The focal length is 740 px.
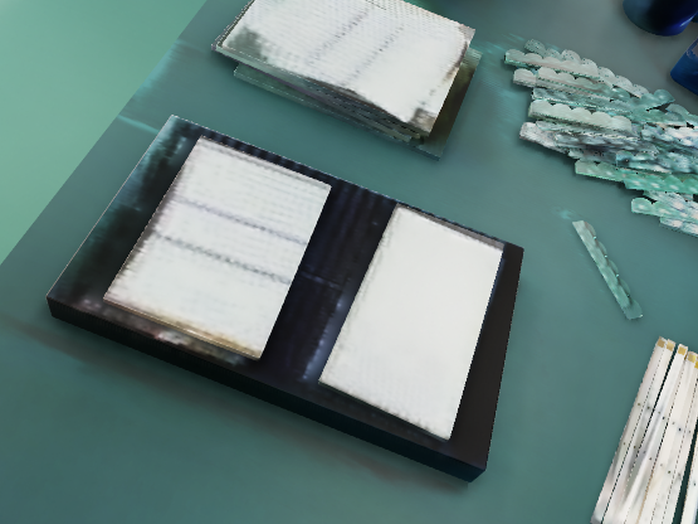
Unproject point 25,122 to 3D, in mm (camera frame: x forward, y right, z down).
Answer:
(1749, -787, -339)

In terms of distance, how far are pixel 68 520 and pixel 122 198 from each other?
0.31m

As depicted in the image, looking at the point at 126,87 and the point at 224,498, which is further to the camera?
the point at 126,87

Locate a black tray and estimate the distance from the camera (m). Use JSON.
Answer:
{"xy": [294, 372], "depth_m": 0.686}

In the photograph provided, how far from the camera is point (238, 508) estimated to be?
65.2 cm

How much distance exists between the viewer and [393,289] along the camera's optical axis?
74.5cm

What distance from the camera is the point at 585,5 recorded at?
113.8cm

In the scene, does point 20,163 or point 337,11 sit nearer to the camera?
point 337,11

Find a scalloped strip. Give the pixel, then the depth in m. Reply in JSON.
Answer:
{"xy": [638, 160], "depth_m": 0.947}

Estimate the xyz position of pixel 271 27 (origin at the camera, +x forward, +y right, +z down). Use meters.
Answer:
(0.937, -0.101, -0.301)

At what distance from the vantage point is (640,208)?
92.9 cm

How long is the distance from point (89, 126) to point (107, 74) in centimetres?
18.2

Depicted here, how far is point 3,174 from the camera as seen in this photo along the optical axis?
5.445ft

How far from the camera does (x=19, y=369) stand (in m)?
0.68

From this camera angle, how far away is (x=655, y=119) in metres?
1.01

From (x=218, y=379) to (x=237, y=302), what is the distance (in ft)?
0.25

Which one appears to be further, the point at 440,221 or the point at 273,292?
the point at 440,221

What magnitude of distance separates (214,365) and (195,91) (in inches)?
15.16

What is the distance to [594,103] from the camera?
98.9cm
